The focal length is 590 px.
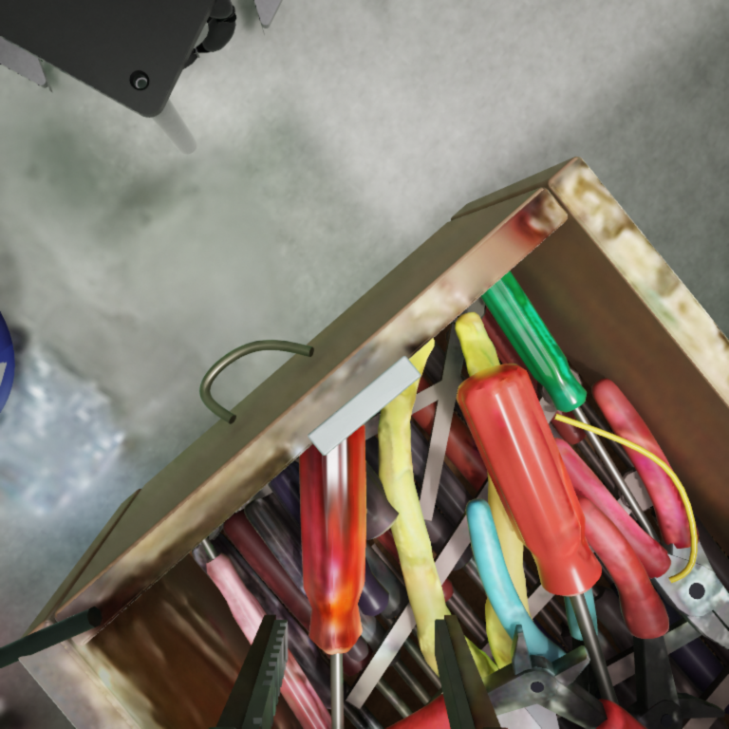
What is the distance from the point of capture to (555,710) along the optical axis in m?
0.23

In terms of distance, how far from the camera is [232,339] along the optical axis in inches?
29.57

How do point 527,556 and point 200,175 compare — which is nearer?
point 527,556

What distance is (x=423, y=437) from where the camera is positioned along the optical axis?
0.27m

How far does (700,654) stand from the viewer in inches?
10.63

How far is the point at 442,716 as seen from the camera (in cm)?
23.1

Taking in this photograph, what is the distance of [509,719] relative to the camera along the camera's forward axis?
246mm

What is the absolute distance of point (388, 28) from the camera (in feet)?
2.37

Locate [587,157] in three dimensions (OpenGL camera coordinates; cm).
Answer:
(29.5, 27.5, -77.7)

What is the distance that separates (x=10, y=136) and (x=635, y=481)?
2.471 ft

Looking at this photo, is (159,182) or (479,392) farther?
(159,182)

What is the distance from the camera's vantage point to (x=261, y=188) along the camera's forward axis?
0.73m

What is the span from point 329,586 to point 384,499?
4.2 centimetres

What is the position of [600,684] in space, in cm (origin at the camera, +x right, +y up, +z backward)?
(9.9, -13.5, -24.7)

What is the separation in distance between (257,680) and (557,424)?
182mm

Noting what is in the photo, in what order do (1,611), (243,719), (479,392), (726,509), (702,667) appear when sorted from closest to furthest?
(243,719) → (479,392) → (726,509) → (702,667) → (1,611)

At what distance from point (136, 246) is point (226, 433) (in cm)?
56.8
